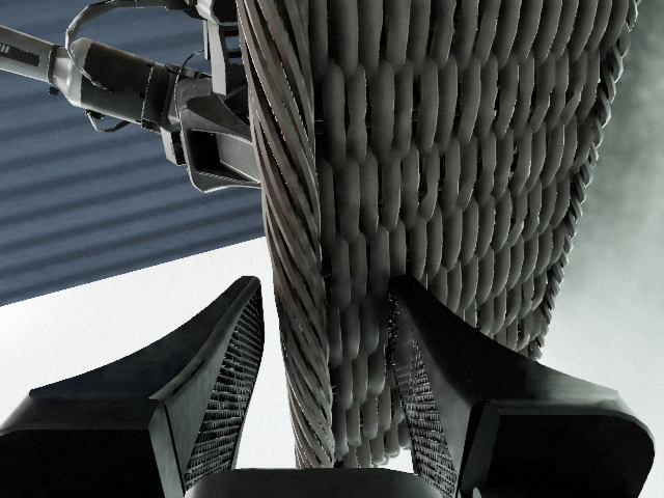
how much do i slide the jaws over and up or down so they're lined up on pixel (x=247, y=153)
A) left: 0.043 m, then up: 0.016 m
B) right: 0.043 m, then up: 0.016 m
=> A
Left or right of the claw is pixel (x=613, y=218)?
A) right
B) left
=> A
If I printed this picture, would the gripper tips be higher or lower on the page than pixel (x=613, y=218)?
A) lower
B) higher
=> A
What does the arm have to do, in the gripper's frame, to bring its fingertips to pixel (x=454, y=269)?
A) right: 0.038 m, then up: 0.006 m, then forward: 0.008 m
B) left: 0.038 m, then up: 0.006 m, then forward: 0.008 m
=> A
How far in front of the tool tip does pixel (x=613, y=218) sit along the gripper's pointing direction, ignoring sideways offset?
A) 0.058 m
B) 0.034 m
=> A
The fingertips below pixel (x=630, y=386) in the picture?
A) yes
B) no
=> B
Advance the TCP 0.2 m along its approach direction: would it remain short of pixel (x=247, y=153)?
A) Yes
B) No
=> B
